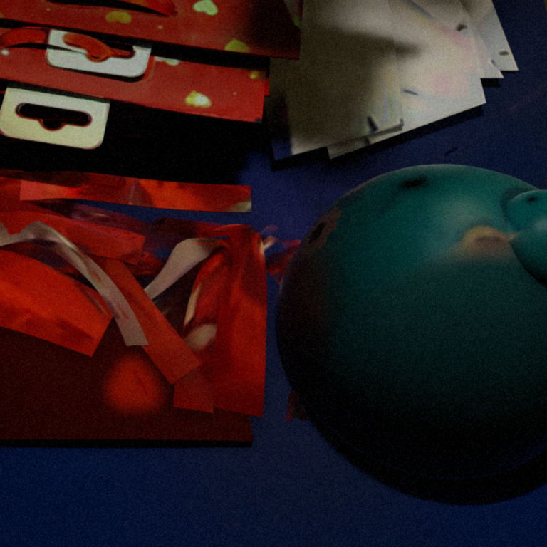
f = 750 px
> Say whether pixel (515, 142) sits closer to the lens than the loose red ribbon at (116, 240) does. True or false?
False
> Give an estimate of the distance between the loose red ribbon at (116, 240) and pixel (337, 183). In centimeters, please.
13.7 cm
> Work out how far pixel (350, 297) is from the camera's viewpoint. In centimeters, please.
32.0 cm
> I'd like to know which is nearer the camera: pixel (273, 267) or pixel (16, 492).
Pixel (16, 492)
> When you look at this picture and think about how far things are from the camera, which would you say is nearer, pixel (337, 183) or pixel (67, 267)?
Pixel (67, 267)
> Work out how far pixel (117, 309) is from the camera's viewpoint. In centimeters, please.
32.1 cm
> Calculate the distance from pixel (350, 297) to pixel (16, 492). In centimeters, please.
16.4 cm
